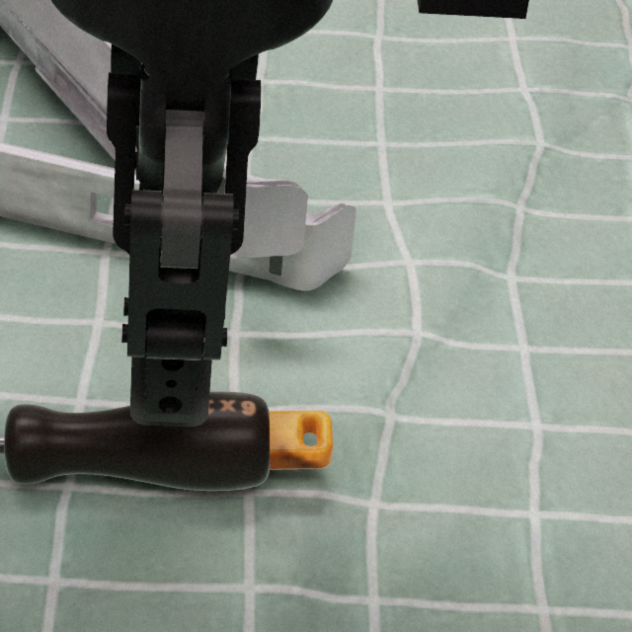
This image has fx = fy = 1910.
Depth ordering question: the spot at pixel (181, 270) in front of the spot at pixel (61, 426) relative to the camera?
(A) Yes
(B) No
A
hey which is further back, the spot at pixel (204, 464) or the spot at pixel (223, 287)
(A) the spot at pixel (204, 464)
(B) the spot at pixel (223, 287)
A
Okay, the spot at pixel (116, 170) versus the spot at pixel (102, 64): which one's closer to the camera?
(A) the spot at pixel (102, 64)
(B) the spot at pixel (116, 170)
B
